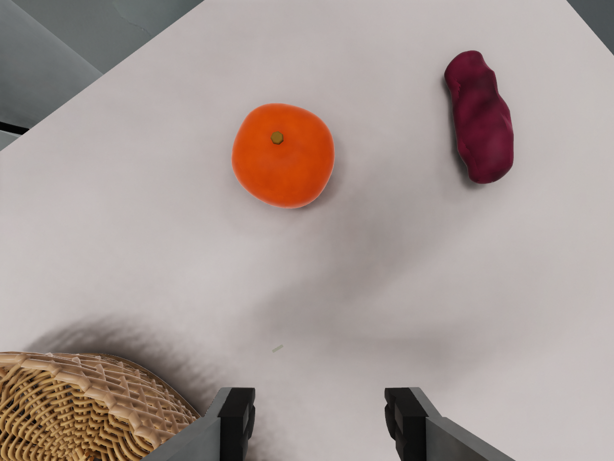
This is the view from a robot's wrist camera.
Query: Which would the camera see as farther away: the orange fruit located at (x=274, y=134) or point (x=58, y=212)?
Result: point (x=58, y=212)
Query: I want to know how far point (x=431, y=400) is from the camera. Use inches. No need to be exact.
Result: roughly 7 in
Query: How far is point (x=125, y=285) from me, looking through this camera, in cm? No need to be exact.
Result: roughly 18 cm
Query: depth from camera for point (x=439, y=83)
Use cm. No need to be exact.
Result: roughly 18 cm
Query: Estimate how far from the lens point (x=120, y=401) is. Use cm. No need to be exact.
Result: roughly 12 cm
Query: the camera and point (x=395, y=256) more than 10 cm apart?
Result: yep
